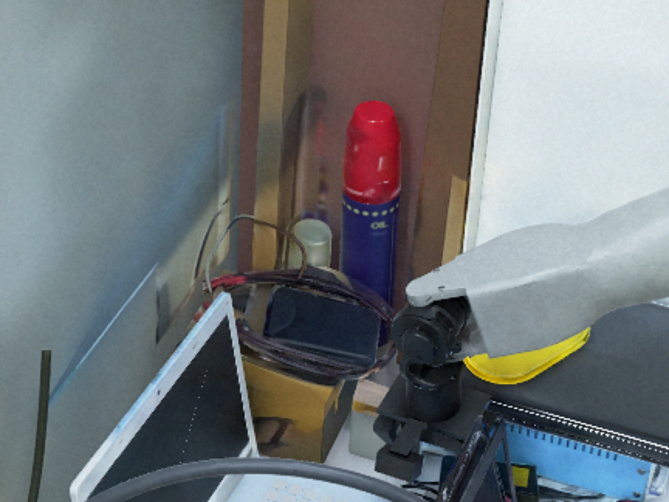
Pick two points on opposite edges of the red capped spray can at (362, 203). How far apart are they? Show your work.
True size: about 6.5 cm
Endpoints: (342, 203), (399, 205)
Size in pixels = sqrt((399 - 342)^2 + (205 - 203)^2) = 57 px
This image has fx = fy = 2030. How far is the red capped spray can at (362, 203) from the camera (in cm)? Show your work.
Distance = focal length * true size / size in pixels = 2030 * 6.5 / 57 = 231.5 cm
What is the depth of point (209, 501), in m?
2.196
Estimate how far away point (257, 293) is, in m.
2.380
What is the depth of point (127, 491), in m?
1.637
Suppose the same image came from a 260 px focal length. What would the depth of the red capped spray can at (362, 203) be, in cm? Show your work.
Distance = focal length * true size / size in pixels = 260 * 6.5 / 57 = 29.6 cm
